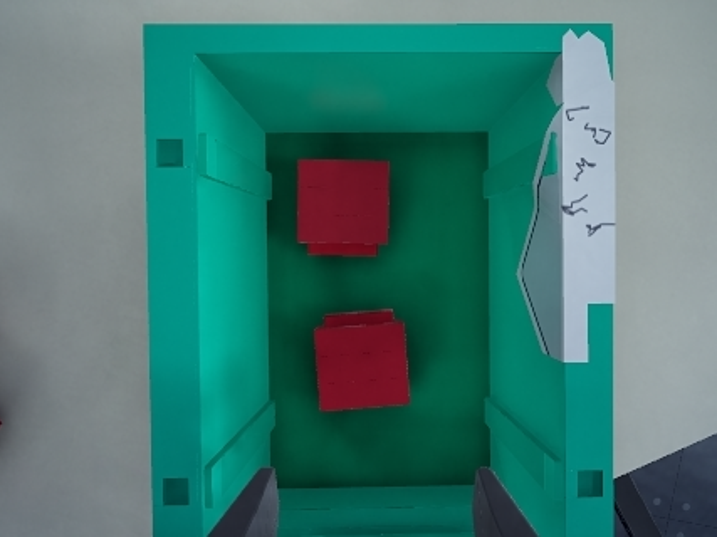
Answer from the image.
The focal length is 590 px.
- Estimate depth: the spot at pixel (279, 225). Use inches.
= 8.8
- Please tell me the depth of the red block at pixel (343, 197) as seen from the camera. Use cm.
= 20.6
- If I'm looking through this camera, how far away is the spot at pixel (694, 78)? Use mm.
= 223
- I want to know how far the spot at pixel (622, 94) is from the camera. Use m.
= 0.223
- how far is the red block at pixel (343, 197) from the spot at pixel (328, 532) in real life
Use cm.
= 11.5
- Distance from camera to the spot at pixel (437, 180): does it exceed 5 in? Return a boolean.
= True
